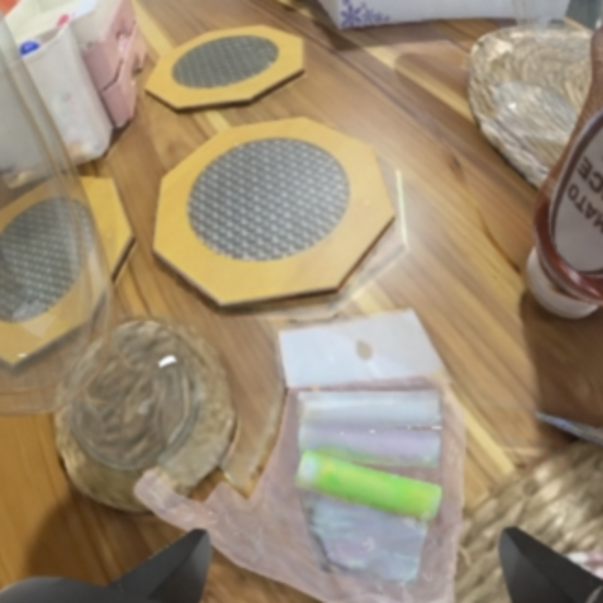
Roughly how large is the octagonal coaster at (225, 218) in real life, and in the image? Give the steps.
Physical span ~ 13.6 cm
Opposite edges: (154, 229), (389, 195)
Apparent span = sqrt((389 - 154)**2 + (229 - 195)**2) = 237 px
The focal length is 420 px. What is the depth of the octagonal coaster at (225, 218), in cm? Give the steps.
Depth = focal length * physical span / apparent span = 420 * 13.6 / 237 = 24.1 cm
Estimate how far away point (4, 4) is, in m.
0.381
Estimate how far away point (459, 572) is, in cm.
12.8
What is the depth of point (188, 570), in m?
0.082
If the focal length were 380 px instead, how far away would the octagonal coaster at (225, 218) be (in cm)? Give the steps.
Depth = focal length * physical span / apparent span = 380 * 13.6 / 237 = 21.8 cm
